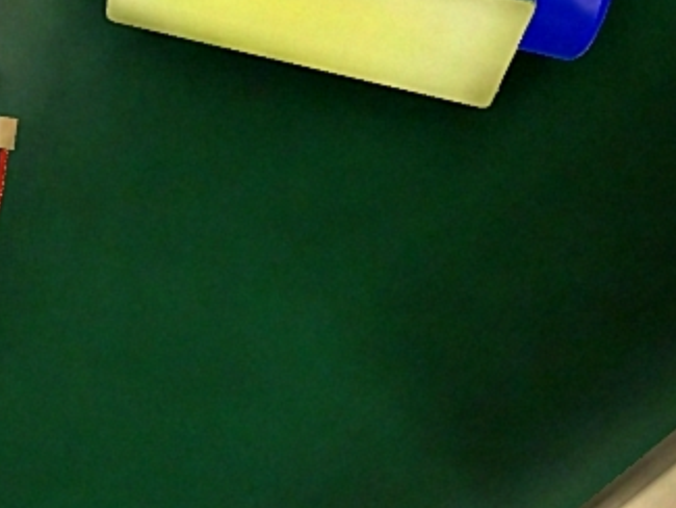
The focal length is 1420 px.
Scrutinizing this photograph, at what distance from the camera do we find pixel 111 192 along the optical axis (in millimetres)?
189

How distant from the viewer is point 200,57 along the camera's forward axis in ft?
0.614

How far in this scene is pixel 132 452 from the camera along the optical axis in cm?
19.4

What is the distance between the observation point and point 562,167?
192mm

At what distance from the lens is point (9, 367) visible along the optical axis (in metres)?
0.191

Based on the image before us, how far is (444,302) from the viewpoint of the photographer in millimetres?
193

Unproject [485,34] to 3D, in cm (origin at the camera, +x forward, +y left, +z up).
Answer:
(16.6, -1.7, 2.5)

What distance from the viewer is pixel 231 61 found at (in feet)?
0.615

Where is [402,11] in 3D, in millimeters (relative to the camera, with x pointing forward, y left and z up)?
(165, -7, 28)

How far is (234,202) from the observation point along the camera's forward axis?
19.0 cm

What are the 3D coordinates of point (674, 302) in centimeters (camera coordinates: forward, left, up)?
(19.5, -4.5, -0.7)

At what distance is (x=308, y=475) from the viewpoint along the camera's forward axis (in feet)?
0.642
